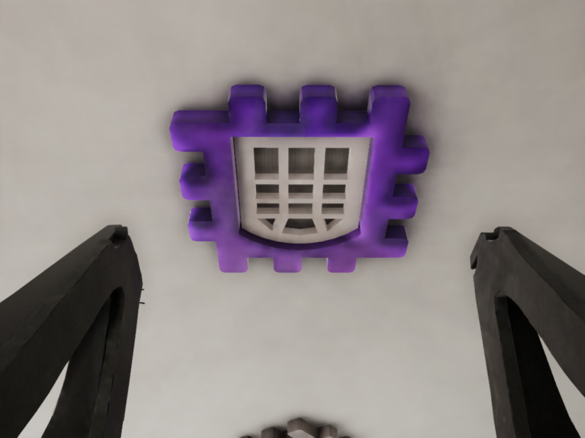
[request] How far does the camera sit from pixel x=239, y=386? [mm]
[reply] 183mm
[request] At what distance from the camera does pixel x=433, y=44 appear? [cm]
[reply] 9.4cm
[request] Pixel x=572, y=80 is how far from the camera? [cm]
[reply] 10.0cm
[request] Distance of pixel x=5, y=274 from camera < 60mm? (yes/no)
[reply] no
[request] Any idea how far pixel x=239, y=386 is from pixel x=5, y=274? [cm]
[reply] 8.8cm
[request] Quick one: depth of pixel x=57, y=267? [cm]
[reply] 8.2cm
